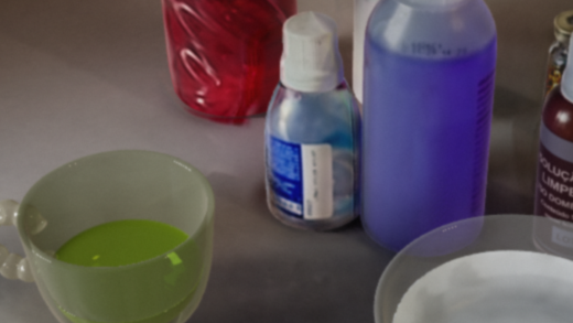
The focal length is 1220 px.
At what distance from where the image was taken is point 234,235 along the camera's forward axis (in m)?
0.482

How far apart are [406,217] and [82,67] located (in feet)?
0.675

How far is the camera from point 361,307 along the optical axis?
1.463 ft

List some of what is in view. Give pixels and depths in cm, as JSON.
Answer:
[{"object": "clear glass cup", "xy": [78, 230], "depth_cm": 44.9}, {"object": "small clear bottle", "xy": [314, 169], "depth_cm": 46.4}, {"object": "purple liquid bottle", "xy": [403, 62], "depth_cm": 41.9}]

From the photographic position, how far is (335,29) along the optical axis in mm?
448

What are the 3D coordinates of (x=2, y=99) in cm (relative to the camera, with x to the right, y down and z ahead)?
(-13.2, -2.9, 56.7)

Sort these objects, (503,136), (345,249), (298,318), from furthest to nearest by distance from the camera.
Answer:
(503,136), (345,249), (298,318)

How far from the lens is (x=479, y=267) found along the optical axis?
0.365 m

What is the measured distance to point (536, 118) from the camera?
54.1cm

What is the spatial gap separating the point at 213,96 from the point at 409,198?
12.7cm

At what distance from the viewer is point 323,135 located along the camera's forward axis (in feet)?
1.502

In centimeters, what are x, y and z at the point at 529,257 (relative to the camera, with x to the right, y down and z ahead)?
(7.3, 2.9, 36.4)

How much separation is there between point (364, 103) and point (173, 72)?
5.23 inches

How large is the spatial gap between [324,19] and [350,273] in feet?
0.315

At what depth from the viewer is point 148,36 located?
610mm

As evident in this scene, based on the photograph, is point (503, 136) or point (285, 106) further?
point (503, 136)

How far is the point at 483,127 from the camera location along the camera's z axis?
0.442 meters

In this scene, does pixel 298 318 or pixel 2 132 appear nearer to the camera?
pixel 298 318
